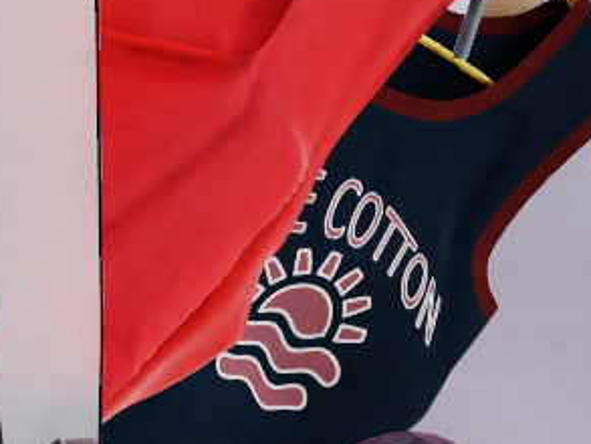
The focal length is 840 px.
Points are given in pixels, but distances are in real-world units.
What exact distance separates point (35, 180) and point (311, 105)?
39.5 cm

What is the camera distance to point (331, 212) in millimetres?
666

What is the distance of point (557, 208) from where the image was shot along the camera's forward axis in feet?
3.156

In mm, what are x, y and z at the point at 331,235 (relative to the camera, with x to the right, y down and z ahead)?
(25, 9, 666)

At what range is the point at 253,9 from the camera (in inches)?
19.16

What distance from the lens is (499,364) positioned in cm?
96.1

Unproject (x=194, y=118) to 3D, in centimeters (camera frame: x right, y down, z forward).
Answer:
(-5.2, -5.4, 43.3)

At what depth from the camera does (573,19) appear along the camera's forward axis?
2.240ft

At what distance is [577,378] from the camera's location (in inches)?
36.08

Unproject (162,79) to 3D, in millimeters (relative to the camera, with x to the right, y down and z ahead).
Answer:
(-69, -74, 434)

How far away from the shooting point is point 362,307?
679 mm

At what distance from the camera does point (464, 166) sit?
2.306 ft

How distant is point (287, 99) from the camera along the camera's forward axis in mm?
441
